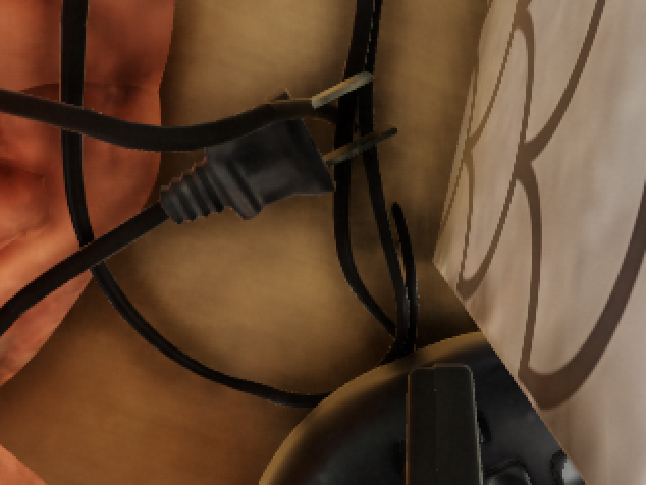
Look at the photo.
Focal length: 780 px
deeper of the surface at (153, 139) and the black power cord @ (286, 162) ... black power cord @ (286, 162)
the surface at (294, 394) depth beyond the surface at (571, 11) (centimeters) ... 8.8
line length the surface at (571, 11) to the black power cord @ (286, 162) (centimeters) ... 7.4
the surface at (361, 320) camera range (centimeters) ... 18.8
depth to the surface at (265, 39) (centimeters) ... 17.8
the surface at (5, 426) z-depth (centimeters) ... 19.4
